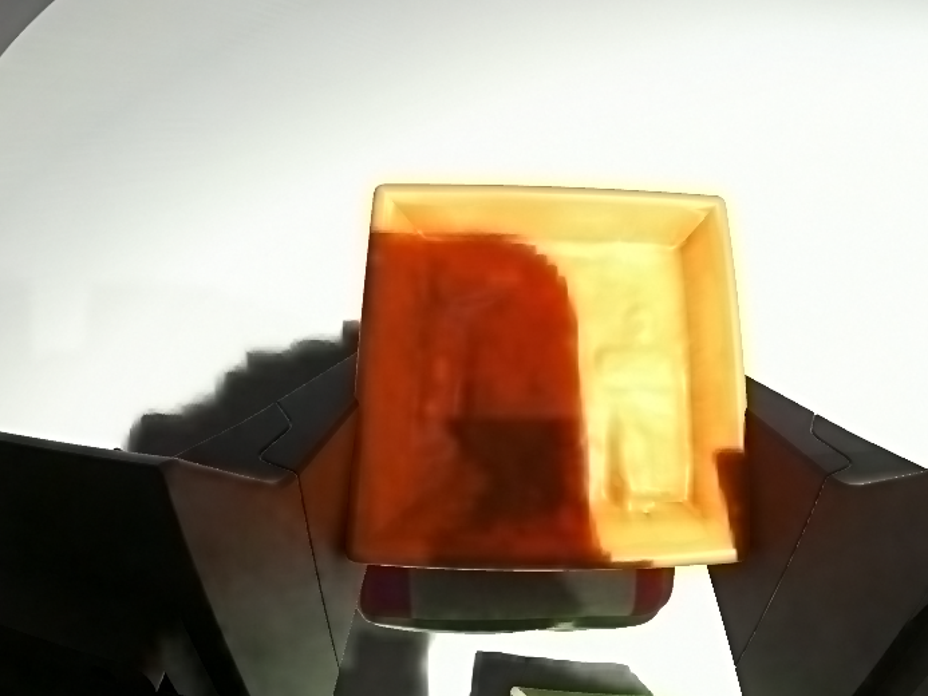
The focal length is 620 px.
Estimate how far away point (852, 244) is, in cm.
27.3
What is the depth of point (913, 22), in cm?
36.7
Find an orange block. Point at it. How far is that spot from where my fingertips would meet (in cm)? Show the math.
Where the fingertips would meet: at (526, 369), depth ≈ 11.3 cm
Orange block: at (472, 450), depth ≈ 8.2 cm
Forward = object depth - fingertip depth = 8.2 - 11.3 = -3.1 cm
Right of the fingertips ≈ -1.0 cm
Down from the fingertips ≈ 0.8 cm
Total distance = sqrt(forward^2 + right^2 + down^2) = sqrt((-3.1)^2 + (-1.0)^2 + 0.8^2) = 3.4 cm
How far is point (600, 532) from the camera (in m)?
0.076
